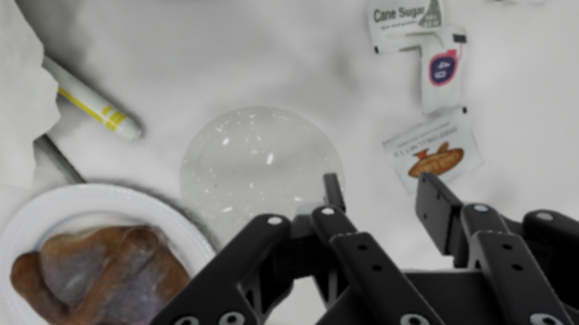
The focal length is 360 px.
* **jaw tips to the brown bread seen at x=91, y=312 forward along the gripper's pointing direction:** 51 mm
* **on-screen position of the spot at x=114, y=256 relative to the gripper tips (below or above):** Below
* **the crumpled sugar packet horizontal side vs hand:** Right
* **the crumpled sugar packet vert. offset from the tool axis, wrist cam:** Up by 54 mm
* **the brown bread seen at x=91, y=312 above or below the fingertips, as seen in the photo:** Below
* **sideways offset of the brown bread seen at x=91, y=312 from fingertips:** Left by 187 mm
